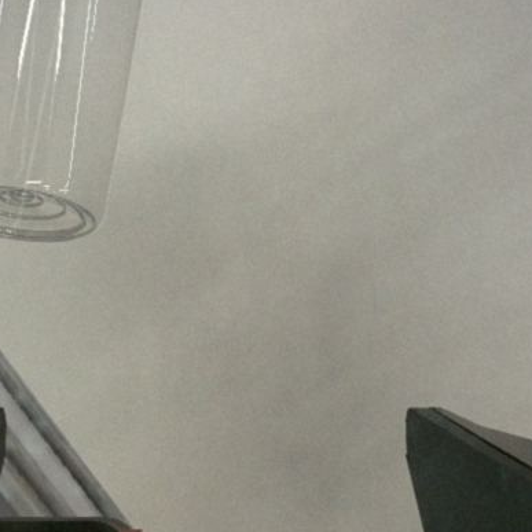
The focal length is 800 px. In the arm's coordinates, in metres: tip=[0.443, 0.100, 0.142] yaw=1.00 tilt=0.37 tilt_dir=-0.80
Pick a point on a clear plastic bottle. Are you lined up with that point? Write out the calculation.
Clear plastic bottle: at (18, 28)
Spot straight below the gripper: (243, 277)
Gap right in the image ≈ -0.061 m
Gap up in the image ≈ 0.094 m
Image right, in the arm's axes = (cos(yaw), sin(yaw)) = (cos(1.00), sin(1.00)) = (0.540, 0.841)
Image up, in the arm's axes = (-sin(yaw), cos(yaw)) = (-0.841, 0.540)
Move = gap right × image right + gap up × image up = -0.061 × (0.540, 0.841) + 0.094 × (-0.841, 0.540) = (-0.112, -0.001) m
New position = tip + move = (0.443, 0.100) + (-0.112, -0.001) = (0.331, 0.099) m
Length of the move = √((-0.112)² + (-0.001)²) = 0.112 m
Lined up (within 0.02 m)? 0.112 ≥ 0.02, so no
